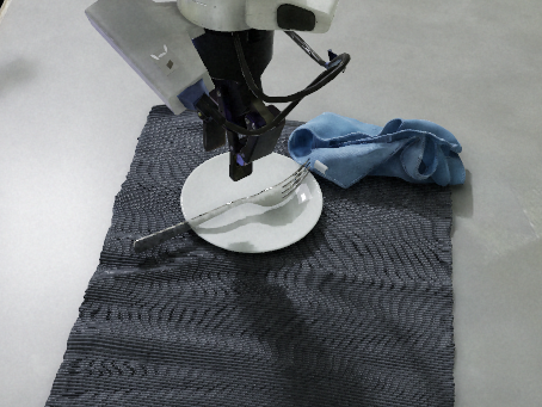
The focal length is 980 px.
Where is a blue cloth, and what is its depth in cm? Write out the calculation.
Location: (414, 149)
Edge pixels: (287, 146), (461, 160)
Size in the image = √((461 - 287)² + (160 - 146)²) = 175 px
True size ≈ 18.2 cm
Distance = focal length × true size / size in the image = 980 × 18.2 / 175 = 101.9 cm
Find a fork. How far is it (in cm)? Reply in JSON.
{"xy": [141, 246], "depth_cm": 90.5}
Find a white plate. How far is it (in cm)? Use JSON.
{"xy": [253, 238], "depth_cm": 93.4}
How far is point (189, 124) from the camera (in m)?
1.061
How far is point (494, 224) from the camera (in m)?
0.980
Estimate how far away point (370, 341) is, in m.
0.859
